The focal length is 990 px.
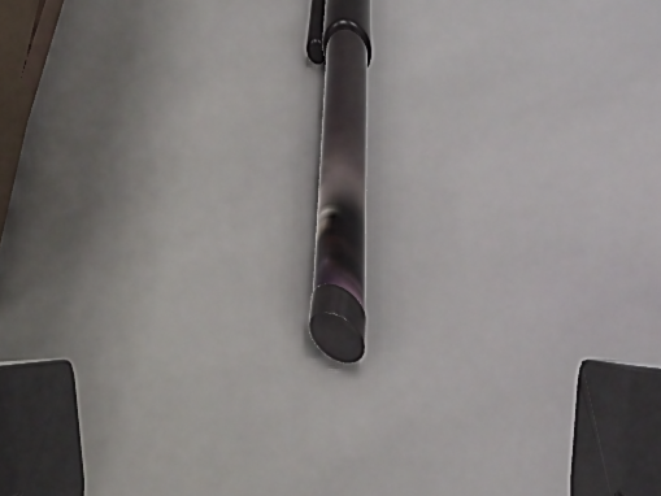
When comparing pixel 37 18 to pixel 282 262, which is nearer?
pixel 282 262

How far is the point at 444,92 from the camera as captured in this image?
0.745 ft

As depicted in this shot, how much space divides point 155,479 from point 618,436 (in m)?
0.107

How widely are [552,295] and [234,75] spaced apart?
0.092m

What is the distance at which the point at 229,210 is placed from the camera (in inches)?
8.04

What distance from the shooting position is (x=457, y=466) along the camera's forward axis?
0.165m

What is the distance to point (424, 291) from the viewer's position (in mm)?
189

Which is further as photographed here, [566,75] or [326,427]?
[566,75]

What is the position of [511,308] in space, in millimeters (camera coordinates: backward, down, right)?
(-186, 11, 34)

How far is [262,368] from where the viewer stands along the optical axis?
17.9 cm

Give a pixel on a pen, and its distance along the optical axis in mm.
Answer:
[342, 214], 189 mm

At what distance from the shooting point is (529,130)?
0.218 metres

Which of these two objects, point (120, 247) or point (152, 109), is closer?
point (120, 247)

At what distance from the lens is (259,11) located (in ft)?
0.815

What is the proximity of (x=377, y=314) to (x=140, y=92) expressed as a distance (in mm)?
83

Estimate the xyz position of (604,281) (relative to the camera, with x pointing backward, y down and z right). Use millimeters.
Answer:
(-190, 6, 53)

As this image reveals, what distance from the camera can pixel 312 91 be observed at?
0.228 m
